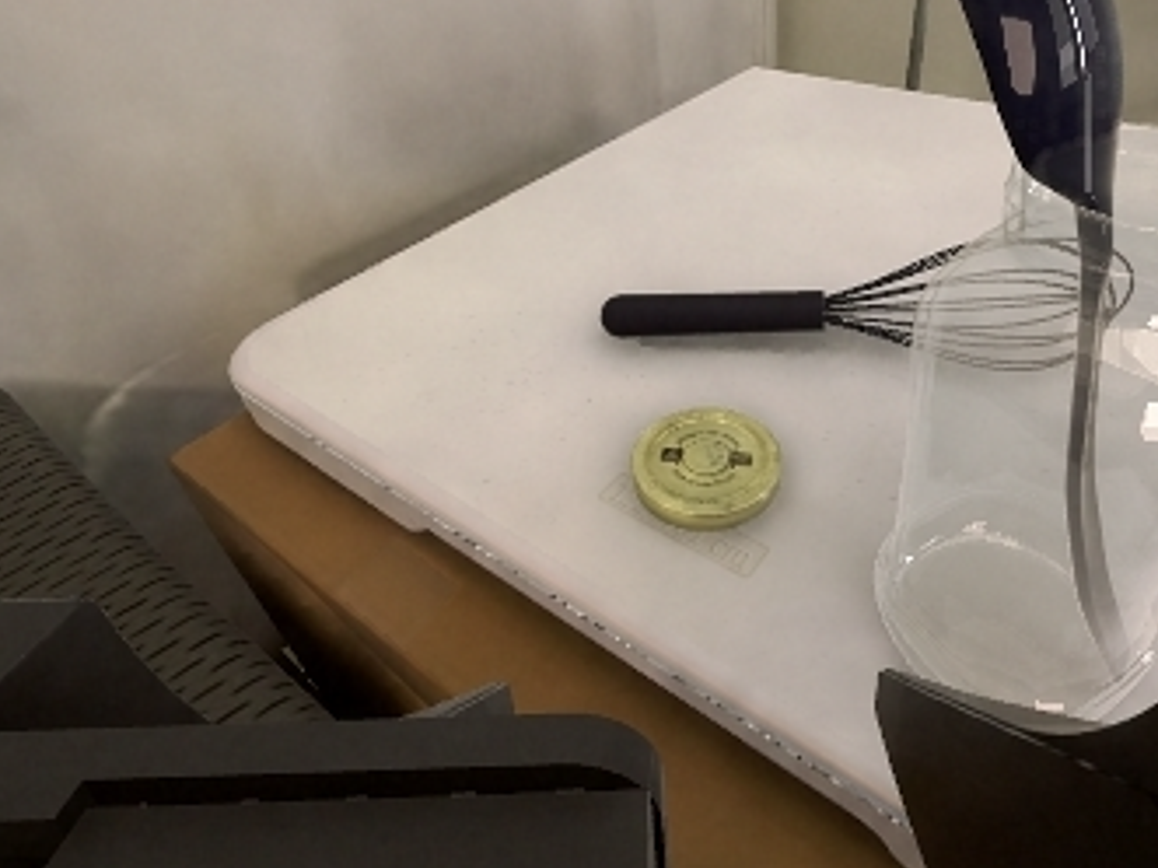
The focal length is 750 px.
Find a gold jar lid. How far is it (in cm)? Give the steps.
Position in the image: (711, 491)
Opposite edges: (630, 469), (779, 469)
Apparent span = 779 − 630 = 149 px
True span ≈ 6.3 cm
Distance from the camera = focal length × true span / apparent span = 750 × 6.3 / 149 = 31.7 cm
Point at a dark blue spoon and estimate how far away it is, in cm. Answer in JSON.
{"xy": [1051, 89], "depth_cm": 14.9}
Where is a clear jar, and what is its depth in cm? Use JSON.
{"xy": [1079, 351], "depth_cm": 15.8}
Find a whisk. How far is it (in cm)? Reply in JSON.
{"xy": [715, 313], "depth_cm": 39.0}
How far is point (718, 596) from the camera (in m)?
0.28
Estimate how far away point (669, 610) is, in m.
0.28
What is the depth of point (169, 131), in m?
0.55
